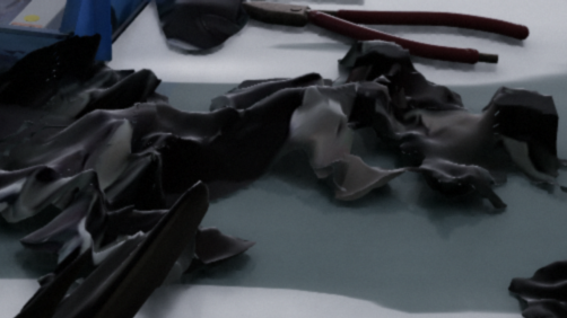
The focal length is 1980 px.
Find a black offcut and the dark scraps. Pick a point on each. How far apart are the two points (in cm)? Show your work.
Black offcut: at (537, 155), depth ≈ 99.1 cm
Dark scraps: at (371, 54), depth ≈ 106.2 cm
Offset across the image ≈ 9.6 cm
Depth offset = 106.2 − 99.1 = 7.1 cm
Distance = √(offset across the image² + depth offset²) = √(9.6² + 7.1²) = 11.9 cm
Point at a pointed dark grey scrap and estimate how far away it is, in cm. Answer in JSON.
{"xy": [144, 259], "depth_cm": 82.8}
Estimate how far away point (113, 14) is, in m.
1.136
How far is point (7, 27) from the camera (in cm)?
106.8
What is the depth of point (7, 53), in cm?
111.4
